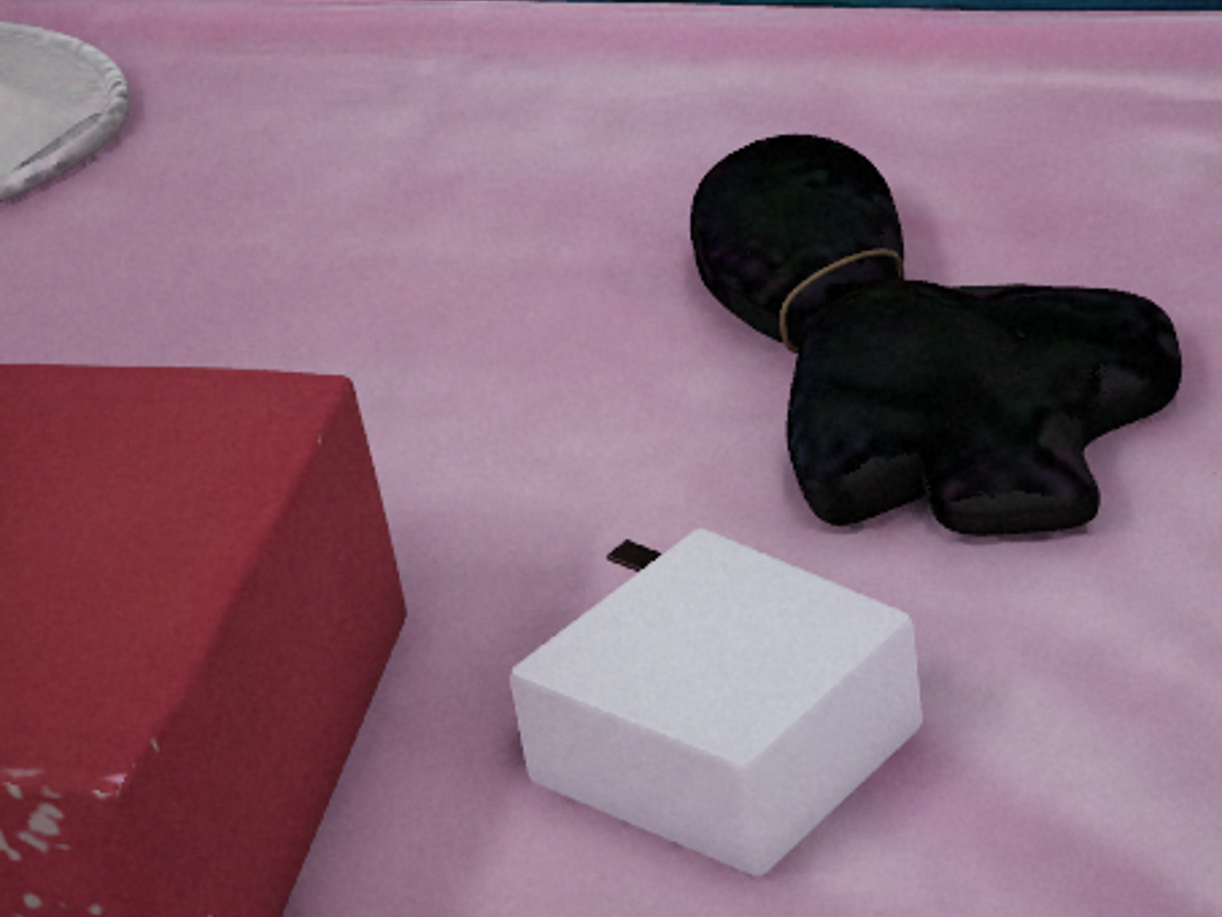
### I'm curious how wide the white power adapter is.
6.0 centimeters

